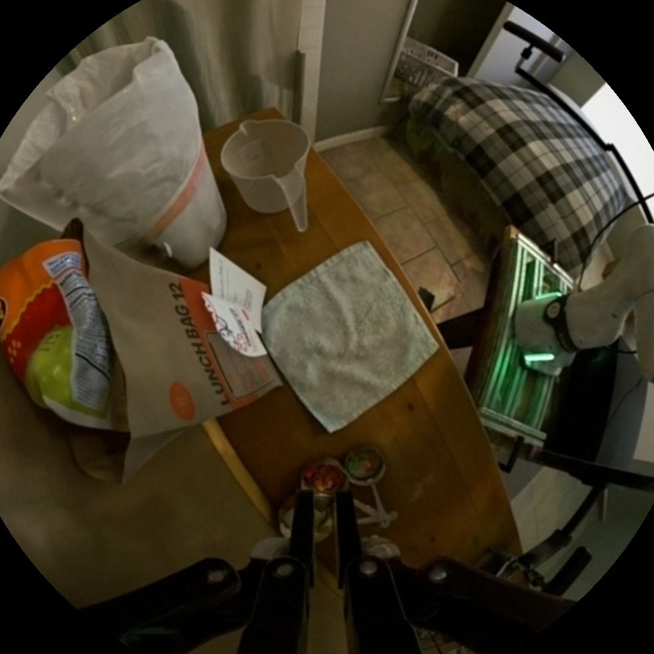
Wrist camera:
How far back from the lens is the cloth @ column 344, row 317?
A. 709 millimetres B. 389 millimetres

B.

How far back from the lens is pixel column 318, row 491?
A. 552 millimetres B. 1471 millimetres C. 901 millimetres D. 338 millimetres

D.

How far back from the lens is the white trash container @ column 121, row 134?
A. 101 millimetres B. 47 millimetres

A.

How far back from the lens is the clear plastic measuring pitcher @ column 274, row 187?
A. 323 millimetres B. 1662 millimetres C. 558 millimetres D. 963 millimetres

A.

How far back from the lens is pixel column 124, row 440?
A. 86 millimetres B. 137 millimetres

B.

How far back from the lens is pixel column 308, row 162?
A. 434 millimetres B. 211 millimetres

A.

